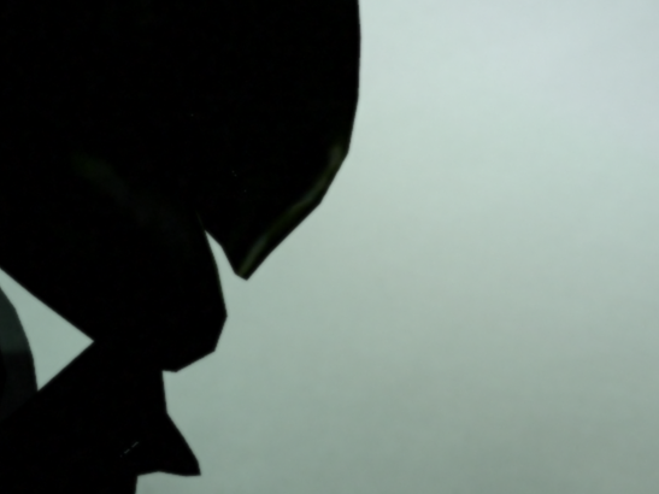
What is the distance between the camera and the point at column 188, row 358? About 49.8 centimeters.
What is the distance between the camera and the point at column 162, row 156? About 53.1 centimeters.
What is the distance between the camera and the point at column 589, row 124? About 78.8 centimeters.
What is the distance between the camera and the point at column 439, row 353? About 71.3 centimeters.
What is the distance between the camera and the point at column 535, row 130? About 78.7 centimeters.
What is the distance between the camera and the point at column 462, row 10? About 83.7 centimeters.
The point at column 116, row 277 is how far from the camera? About 48.4 centimeters.
